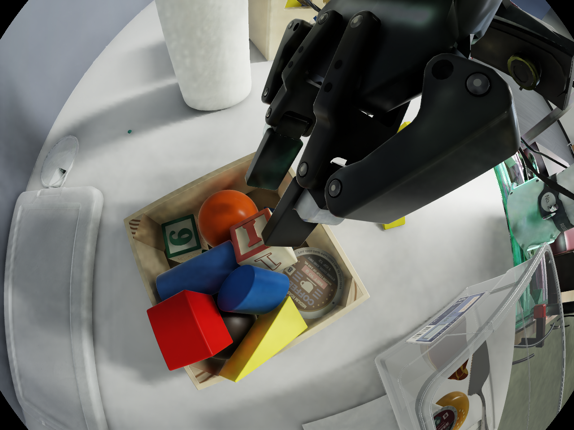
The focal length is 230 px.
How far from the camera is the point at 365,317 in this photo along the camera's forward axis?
0.640 ft

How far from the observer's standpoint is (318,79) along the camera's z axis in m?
0.084

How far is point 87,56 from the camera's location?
261 mm

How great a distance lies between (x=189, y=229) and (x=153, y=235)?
3.3cm

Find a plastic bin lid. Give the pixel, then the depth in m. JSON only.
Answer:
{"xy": [66, 350], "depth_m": 0.137}

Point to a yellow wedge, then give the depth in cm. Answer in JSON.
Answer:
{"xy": [263, 346], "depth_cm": 11.5}

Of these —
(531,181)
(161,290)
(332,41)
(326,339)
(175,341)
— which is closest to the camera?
(332,41)

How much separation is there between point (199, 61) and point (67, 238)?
9.38 inches

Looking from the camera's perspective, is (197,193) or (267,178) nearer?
(267,178)

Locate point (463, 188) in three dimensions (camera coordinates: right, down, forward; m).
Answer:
(0.246, -0.037, 0.256)

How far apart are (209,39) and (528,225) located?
0.609 m

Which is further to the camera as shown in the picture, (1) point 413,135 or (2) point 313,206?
(2) point 313,206

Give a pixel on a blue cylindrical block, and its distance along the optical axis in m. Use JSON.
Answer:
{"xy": [263, 290], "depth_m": 0.126}

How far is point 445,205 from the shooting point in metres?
0.243

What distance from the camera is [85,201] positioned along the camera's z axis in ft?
0.613

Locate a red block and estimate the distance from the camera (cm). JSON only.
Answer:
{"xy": [188, 331], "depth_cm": 10.5}

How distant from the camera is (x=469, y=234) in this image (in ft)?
0.770

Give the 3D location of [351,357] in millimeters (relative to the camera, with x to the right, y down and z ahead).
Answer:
(60, 133, 182)

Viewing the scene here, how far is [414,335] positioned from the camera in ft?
0.571

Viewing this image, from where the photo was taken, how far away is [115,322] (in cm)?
16.8

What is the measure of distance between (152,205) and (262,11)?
0.290 m
